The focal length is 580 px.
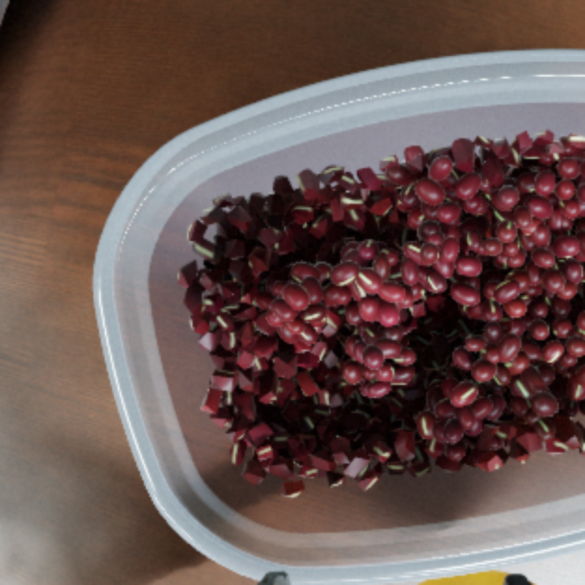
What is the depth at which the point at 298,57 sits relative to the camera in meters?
0.20

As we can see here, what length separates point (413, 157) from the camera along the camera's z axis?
0.489ft

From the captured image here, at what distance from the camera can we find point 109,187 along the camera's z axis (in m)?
0.21

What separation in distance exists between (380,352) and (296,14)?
128 mm

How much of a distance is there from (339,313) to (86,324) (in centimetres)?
10.6

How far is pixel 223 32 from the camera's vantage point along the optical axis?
0.20 metres

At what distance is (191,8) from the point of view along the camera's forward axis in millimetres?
204

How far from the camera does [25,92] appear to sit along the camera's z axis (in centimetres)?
22.2

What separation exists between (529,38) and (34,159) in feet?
0.63

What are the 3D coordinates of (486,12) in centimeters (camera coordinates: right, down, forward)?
(6.2, -10.2, 18.0)

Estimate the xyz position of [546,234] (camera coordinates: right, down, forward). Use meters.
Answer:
(0.068, -0.018, 0.147)

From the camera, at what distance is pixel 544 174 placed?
142mm

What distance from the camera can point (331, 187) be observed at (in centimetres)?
17.0

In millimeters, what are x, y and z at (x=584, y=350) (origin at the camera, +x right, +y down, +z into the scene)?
(78, 14, 141)

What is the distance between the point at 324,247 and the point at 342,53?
2.94 inches

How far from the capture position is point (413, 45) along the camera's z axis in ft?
0.61
